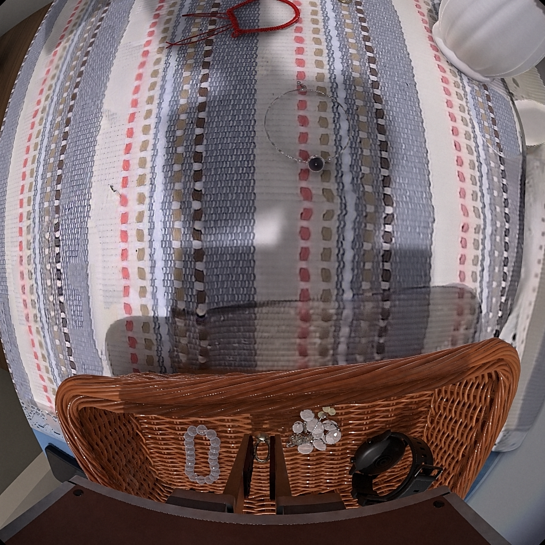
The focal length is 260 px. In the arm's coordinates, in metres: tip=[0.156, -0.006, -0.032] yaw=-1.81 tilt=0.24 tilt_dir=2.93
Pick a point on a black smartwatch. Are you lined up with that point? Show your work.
Black smartwatch: at (378, 454)
Going straight down, the gripper lands at: (263, 426)
Gap right in the picture ≈ 0.089 m
Gap up in the picture ≈ -0.026 m
Picture right, in the arm's axes = (cos(yaw), sin(yaw)) = (cos(-1.81), sin(-1.81)) = (-0.237, -0.972)
Picture up, in the arm's axes = (-sin(yaw), cos(yaw)) = (0.972, -0.237)
Move = gap right × picture right + gap up × picture up = 0.089 × (-0.237, -0.972) + (-0.026) × (0.972, -0.237) = (-0.046, -0.080) m
Goal = tip + move = (0.156, -0.006) + (-0.046, -0.080) = (0.110, -0.086) m
Length of the move = √((-0.046)² + (-0.080)²) = 0.092 m
Lined up (within 0.02 m)? 0.092 ≥ 0.02, so no
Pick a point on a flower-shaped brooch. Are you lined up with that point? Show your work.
Flower-shaped brooch: at (315, 429)
Going straight down, the gripper lands at: (263, 426)
Gap right in the picture ≈ 0.037 m
Gap up in the picture ≈ 0.006 m
Picture right, in the arm's axes = (cos(yaw), sin(yaw)) = (cos(-1.81), sin(-1.81)) = (-0.237, -0.972)
Picture up, in the arm's axes = (-sin(yaw), cos(yaw)) = (0.972, -0.237)
Move = gap right × picture right + gap up × picture up = 0.037 × (-0.237, -0.972) + 0.006 × (0.972, -0.237) = (-0.003, -0.037) m
Goal = tip + move = (0.156, -0.006) + (-0.003, -0.037) = (0.153, -0.043) m
Length of the move = √((-0.003)² + (-0.037)²) = 0.037 m
Lined up (within 0.02 m)? 0.037 ≥ 0.02, so no
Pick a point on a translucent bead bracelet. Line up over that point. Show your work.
Translucent bead bracelet: at (214, 477)
Going straight down, the gripper lands at: (263, 426)
Gap right in the picture ≈ -0.041 m
Gap up in the picture ≈ -0.054 m
Picture right, in the arm's axes = (cos(yaw), sin(yaw)) = (cos(-1.81), sin(-1.81)) = (-0.237, -0.972)
Picture up, in the arm's axes = (-sin(yaw), cos(yaw)) = (0.972, -0.237)
Move = gap right × picture right + gap up × picture up = -0.041 × (-0.237, -0.972) + (-0.054) × (0.972, -0.237) = (-0.043, 0.053) m
Goal = tip + move = (0.156, -0.006) + (-0.043, 0.053) = (0.113, 0.047) m
Length of the move = √((-0.043)² + 0.053²) = 0.068 m
Lined up before moving (within 0.02 m)? 0.068 ≥ 0.02, so no
